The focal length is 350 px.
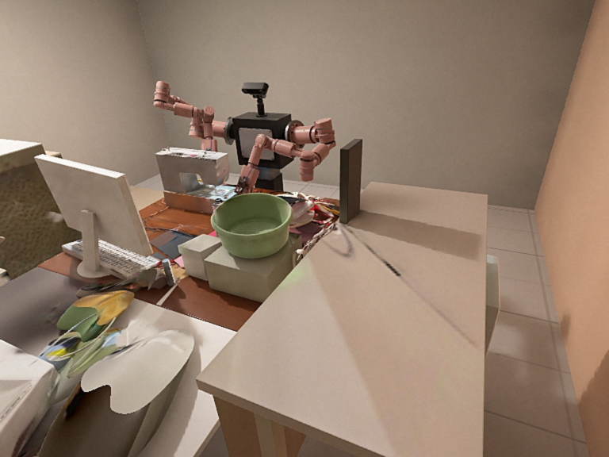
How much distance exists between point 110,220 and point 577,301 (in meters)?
2.390

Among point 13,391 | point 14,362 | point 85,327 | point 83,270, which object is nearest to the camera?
point 13,391

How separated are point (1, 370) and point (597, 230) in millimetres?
2553

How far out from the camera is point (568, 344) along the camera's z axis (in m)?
2.006

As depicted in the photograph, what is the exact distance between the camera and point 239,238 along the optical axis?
1.131 meters

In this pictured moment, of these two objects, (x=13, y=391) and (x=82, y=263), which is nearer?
(x=13, y=391)

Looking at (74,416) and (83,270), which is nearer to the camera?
(74,416)

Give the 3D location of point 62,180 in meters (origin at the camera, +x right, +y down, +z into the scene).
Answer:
(-0.923, -0.183, 1.352)

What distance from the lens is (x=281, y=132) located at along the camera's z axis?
1995mm

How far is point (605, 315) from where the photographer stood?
64.19 inches

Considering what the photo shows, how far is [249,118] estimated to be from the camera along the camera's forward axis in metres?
1.997

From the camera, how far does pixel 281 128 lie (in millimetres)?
1988

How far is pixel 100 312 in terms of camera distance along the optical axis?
3.692 ft

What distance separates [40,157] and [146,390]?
3.510 feet

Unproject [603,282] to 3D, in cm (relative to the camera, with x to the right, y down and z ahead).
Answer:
(144.0, 25.8, 170.7)

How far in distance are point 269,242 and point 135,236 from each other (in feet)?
1.631

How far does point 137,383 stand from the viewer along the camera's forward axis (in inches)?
33.22
